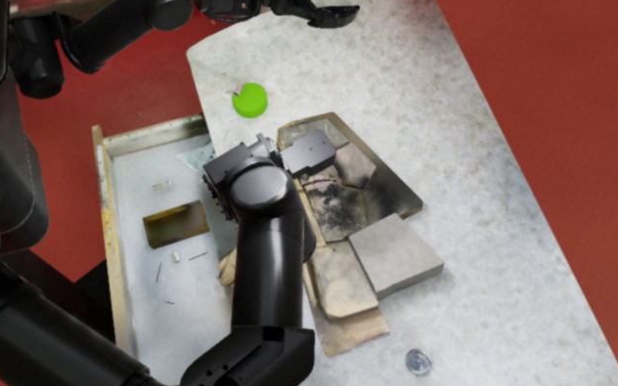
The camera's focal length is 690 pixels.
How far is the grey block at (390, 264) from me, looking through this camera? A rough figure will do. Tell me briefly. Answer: About 41 inches.
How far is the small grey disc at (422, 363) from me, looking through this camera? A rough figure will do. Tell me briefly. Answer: About 41 inches.
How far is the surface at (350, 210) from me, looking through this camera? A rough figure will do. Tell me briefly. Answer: About 43 inches.
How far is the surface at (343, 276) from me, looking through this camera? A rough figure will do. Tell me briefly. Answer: About 42 inches.
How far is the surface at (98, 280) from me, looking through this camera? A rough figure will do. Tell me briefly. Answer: About 74 inches.
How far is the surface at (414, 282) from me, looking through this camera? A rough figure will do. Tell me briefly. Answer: About 42 inches.
